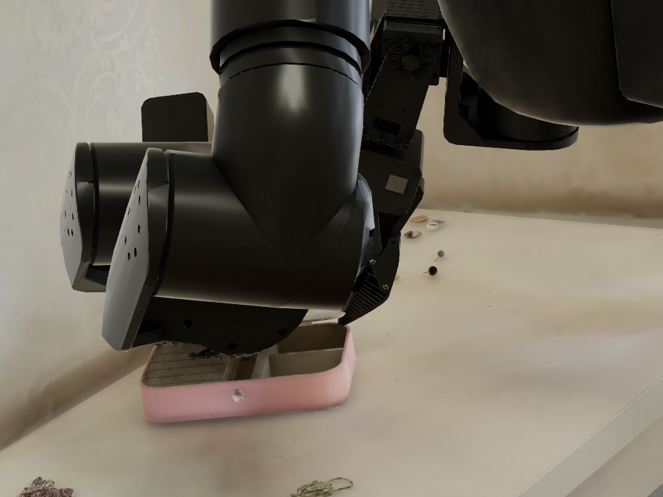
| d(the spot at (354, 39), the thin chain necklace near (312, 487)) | 52 cm |
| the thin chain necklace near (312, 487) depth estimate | 172 cm |
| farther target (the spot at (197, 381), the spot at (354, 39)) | the spot at (197, 381) |
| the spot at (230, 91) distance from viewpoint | 127 cm |
